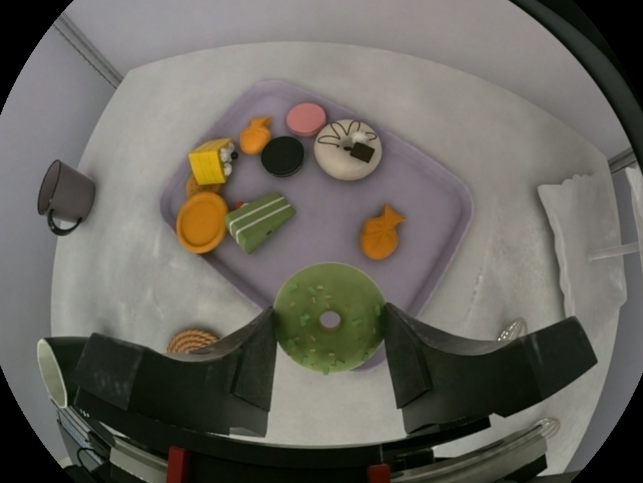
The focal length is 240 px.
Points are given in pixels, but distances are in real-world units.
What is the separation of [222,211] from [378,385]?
23.2cm

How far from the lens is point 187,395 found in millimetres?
42

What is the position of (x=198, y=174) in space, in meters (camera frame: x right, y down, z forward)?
(-0.127, -0.069, 0.218)

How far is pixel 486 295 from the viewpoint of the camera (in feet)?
0.70

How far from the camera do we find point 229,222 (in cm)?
19.9

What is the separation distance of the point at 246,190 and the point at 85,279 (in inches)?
12.51

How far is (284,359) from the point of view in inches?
8.47

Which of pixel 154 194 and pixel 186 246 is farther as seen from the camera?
pixel 154 194

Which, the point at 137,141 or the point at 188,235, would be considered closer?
the point at 188,235

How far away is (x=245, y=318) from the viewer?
22.4 cm

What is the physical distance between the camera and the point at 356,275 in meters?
0.13

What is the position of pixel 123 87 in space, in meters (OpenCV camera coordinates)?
(-0.430, -0.332, 0.312)

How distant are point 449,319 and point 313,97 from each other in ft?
0.94

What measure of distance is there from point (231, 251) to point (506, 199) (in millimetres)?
324

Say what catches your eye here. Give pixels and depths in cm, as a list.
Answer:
- green donut (346, 281): 12.7 cm
- pink macaron (301, 123): 24.1 cm
- small orange pastry (384, 239): 21.1 cm
- purple gray mug (61, 191): 19.0 cm

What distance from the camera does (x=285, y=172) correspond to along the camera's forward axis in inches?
9.14

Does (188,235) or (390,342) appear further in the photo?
(188,235)

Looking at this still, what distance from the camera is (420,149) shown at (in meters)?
0.24
